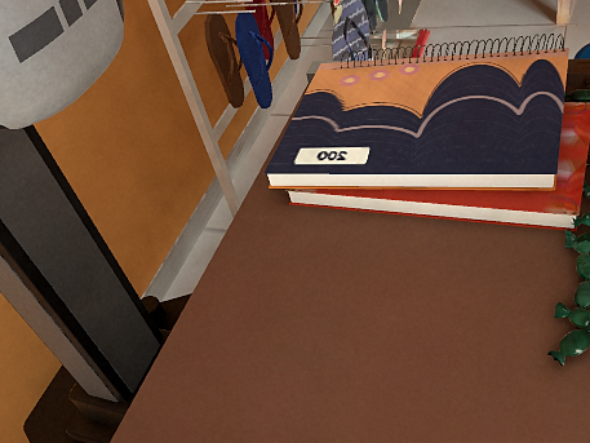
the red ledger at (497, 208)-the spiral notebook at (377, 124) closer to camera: red ledger
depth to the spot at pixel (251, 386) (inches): 20
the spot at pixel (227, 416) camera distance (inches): 20
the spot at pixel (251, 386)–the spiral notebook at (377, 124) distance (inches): 12
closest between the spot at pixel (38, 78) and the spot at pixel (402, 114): spot at pixel (38, 78)
